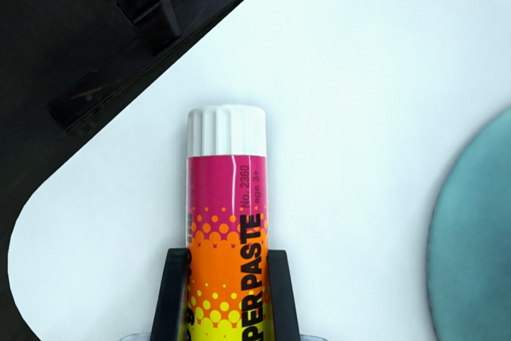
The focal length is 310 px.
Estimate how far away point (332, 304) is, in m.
0.124
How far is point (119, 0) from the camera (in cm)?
48.2
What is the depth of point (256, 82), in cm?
13.6
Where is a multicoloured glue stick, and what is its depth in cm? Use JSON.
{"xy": [219, 258], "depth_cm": 9.6}
